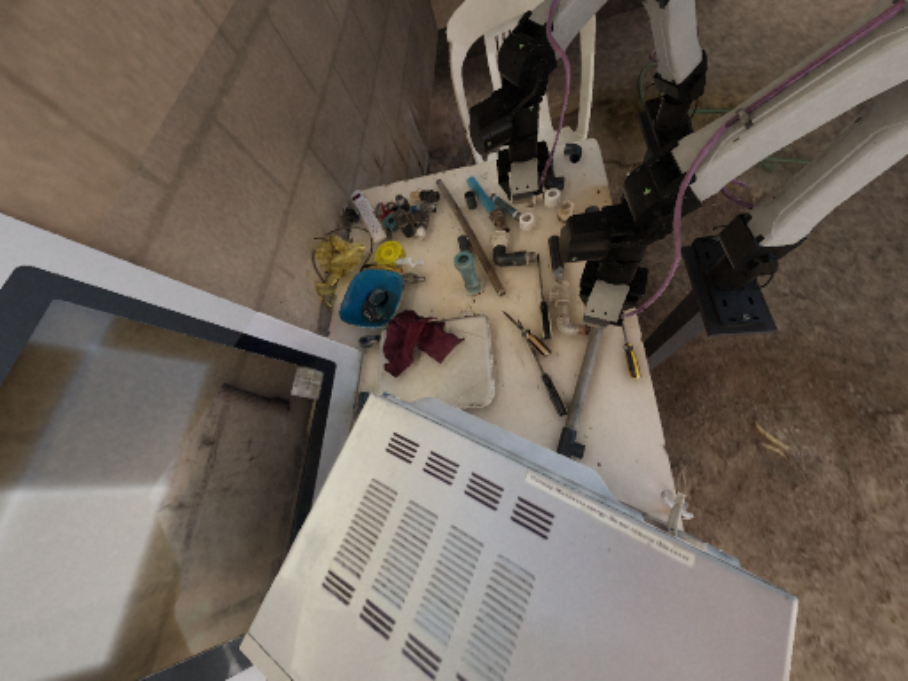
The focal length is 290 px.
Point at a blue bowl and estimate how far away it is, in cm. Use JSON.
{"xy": [373, 279], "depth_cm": 80.8}
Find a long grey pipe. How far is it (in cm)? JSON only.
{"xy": [564, 442], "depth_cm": 54.1}
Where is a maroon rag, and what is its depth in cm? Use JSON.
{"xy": [417, 327], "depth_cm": 64.1}
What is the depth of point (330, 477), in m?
0.38
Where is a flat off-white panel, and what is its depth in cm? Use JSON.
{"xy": [465, 375], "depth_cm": 63.3}
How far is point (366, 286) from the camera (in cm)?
81.4
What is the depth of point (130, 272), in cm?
41.4
